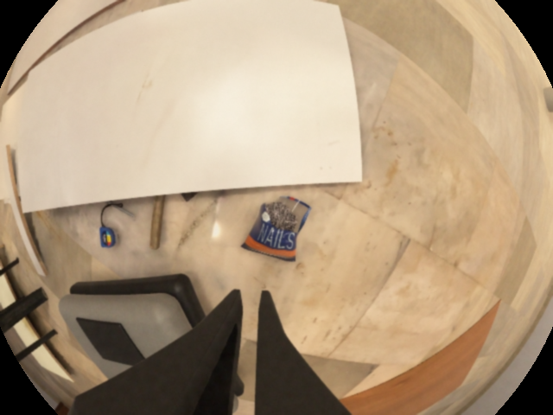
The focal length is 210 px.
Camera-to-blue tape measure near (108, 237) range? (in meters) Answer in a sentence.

It's roughly 0.441 meters from the lens.

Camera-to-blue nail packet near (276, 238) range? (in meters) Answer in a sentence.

It's roughly 0.431 meters from the lens.

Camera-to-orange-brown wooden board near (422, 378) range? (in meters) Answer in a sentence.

It's roughly 0.691 meters from the lens.

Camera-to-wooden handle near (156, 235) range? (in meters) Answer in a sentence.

It's roughly 0.457 meters from the lens.

